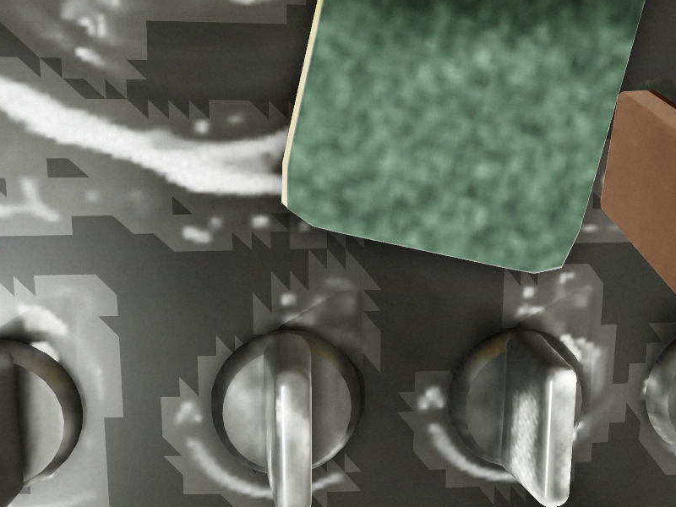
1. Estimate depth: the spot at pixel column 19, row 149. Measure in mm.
approx. 172 mm
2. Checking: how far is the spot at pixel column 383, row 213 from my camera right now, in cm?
approx. 16.4 cm
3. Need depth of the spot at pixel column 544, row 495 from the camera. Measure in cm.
approx. 17.7 cm
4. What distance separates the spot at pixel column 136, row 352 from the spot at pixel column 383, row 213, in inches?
approx. 3.0 in
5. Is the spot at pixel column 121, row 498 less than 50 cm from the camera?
yes
